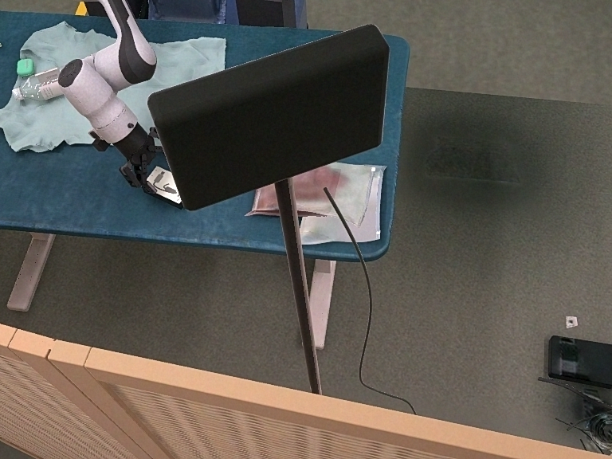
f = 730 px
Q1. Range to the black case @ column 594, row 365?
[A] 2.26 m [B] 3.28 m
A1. A

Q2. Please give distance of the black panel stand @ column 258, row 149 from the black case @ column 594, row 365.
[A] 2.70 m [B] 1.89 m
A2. B

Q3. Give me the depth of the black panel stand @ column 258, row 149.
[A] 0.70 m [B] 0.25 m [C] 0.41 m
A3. A

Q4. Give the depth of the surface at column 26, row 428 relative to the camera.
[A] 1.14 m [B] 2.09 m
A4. A

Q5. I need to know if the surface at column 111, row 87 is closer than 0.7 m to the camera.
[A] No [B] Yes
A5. A

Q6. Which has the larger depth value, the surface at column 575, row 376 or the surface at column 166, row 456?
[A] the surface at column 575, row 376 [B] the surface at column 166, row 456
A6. A

